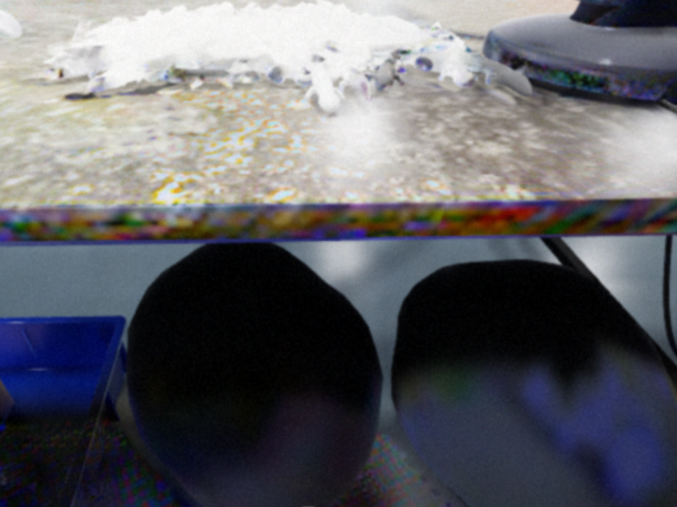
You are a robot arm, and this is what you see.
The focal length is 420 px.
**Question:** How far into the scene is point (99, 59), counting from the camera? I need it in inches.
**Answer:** 11.7 in

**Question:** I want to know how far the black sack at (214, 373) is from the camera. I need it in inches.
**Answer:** 22.7 in

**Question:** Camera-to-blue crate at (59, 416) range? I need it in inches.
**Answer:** 31.5 in

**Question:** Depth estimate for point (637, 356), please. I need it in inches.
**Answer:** 27.1 in

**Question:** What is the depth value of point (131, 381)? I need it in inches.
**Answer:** 24.2 in

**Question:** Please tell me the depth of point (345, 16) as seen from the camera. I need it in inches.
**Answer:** 14.0 in

